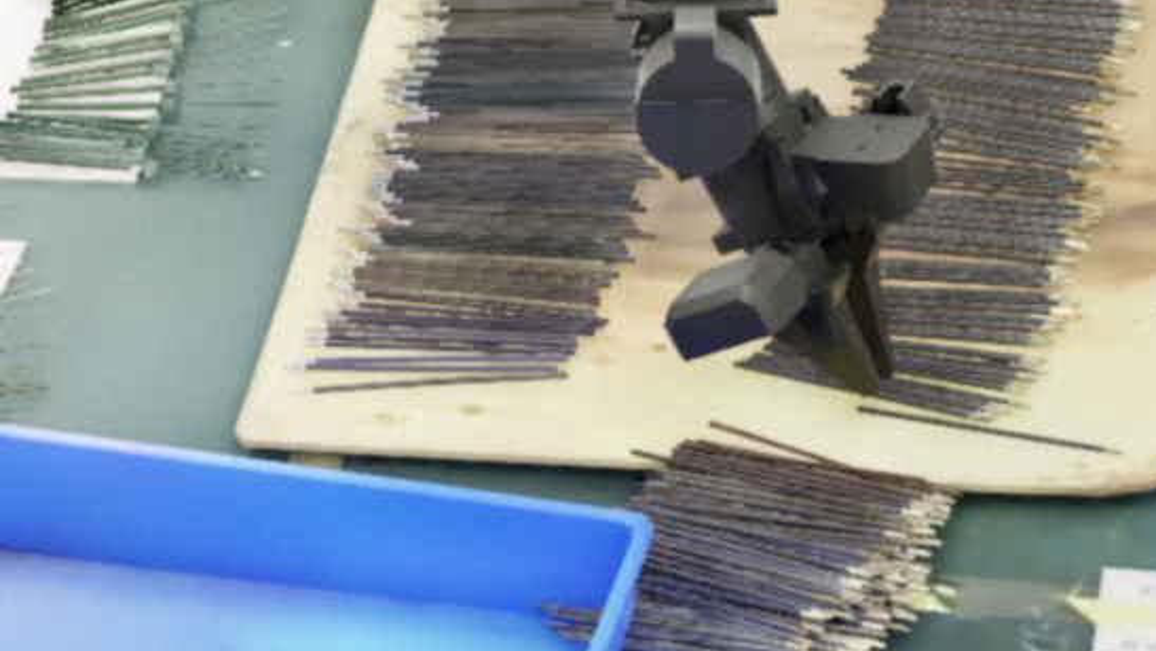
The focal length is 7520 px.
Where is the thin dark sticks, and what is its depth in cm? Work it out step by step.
Location: (626, 229)
Edges: (363, 209), (635, 224)
Size in pixels = sqrt((635 - 363)^2 + (224 - 209)^2) = 272 px
Actual size: about 13.6 cm
Depth = focal length * actual size / size in pixels = 7520 * 13.6 / 272 = 376.0 cm
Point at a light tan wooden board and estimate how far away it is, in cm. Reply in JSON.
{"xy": [1106, 389], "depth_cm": 362.0}
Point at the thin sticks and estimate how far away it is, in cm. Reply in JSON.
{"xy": [905, 594], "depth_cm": 351.0}
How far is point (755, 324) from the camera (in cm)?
349.0
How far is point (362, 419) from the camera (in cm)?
361.3
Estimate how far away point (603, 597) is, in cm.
349.8
